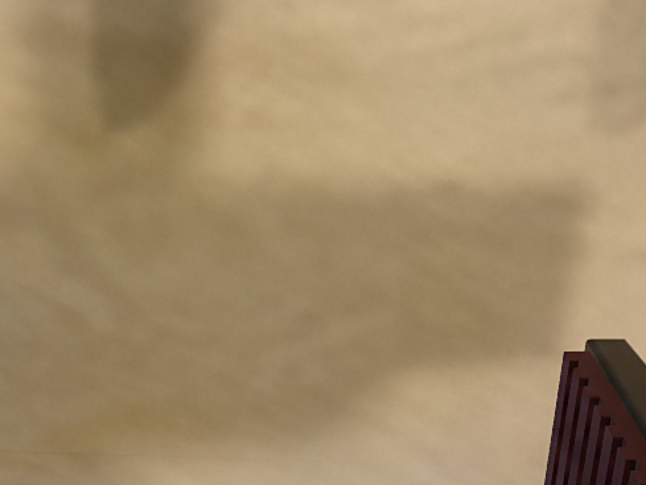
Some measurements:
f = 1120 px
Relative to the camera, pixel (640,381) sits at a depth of 12.3 cm.
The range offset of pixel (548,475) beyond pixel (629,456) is 2.6 cm.
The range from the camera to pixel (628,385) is 12.2 cm.
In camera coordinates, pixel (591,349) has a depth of 13.1 cm.
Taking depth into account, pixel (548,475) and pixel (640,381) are 2.0 cm apart.
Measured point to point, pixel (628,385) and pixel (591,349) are 1.0 cm apart.
